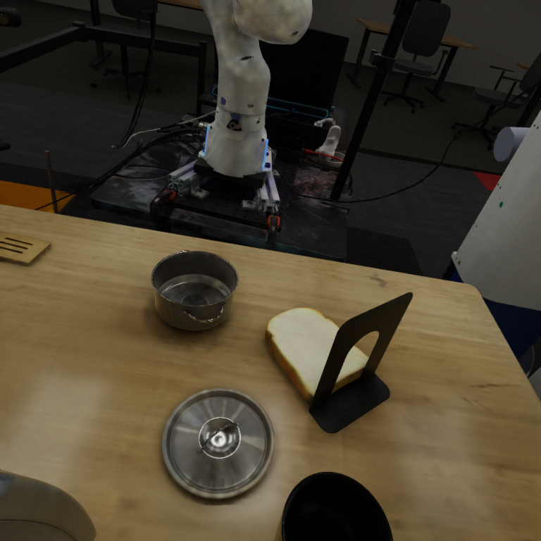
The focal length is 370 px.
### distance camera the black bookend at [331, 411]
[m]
0.456 meters

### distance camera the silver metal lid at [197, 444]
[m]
0.393 meters

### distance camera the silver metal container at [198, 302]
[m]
0.563 meters

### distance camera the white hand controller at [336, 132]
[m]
1.130 meters

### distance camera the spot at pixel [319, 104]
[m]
1.242 meters

